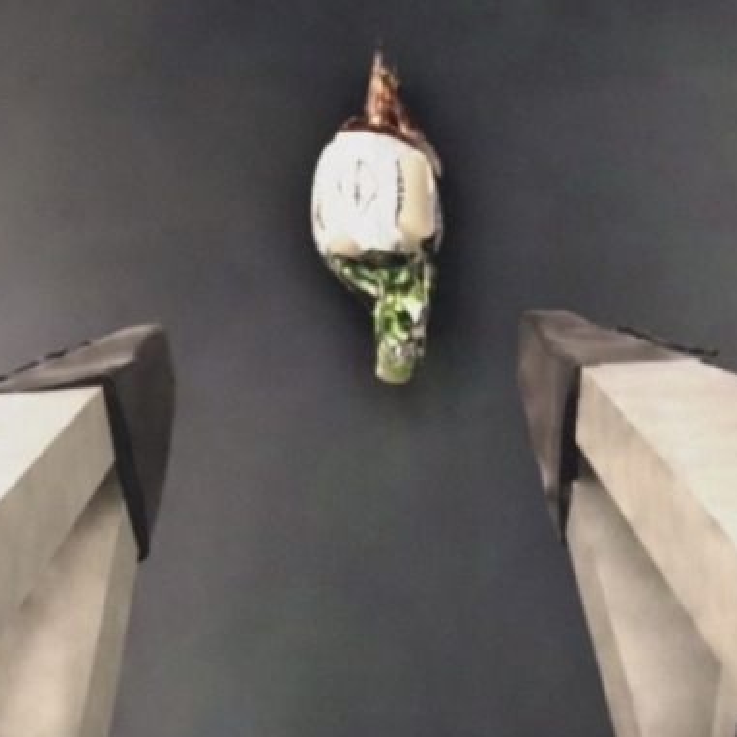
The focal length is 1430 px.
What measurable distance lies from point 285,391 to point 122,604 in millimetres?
93

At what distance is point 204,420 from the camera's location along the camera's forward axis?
0.233 m

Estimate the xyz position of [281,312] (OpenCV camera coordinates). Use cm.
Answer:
(-1.5, -0.9, 24.2)

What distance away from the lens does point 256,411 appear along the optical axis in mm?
234

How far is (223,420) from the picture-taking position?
23.3cm

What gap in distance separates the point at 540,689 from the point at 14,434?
112 millimetres

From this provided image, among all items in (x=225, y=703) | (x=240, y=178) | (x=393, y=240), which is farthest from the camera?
(x=240, y=178)

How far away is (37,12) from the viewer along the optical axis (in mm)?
272

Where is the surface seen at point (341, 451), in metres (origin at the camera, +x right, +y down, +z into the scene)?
(-0.004, 0.013, 0.230)

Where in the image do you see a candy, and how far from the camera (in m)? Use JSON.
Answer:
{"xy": [391, 130], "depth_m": 0.242}

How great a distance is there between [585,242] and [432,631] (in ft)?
0.242

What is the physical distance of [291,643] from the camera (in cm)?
21.6

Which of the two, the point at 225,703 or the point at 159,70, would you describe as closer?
the point at 225,703

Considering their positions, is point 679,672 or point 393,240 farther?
point 393,240

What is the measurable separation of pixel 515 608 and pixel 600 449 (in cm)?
9.1

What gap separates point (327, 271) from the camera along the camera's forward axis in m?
0.245

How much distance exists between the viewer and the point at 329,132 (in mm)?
258

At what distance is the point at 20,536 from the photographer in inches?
4.39
